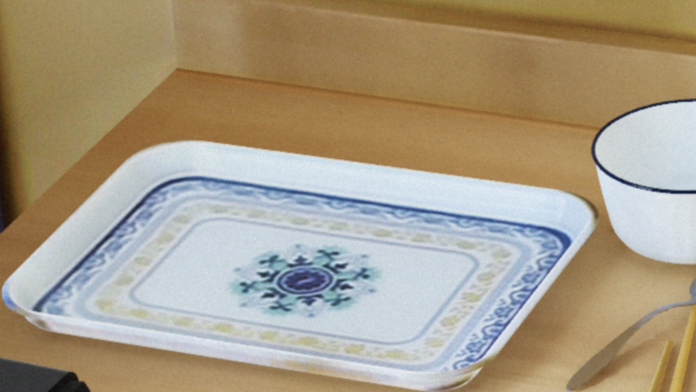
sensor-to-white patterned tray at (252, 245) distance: 245 centimeters.
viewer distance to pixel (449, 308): 237 centimeters.
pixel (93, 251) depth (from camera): 246 centimeters.
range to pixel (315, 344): 234 centimeters.
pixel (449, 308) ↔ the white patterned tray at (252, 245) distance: 15 centimeters.
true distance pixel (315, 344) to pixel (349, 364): 6 centimeters.
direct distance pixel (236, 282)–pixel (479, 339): 16 centimeters.
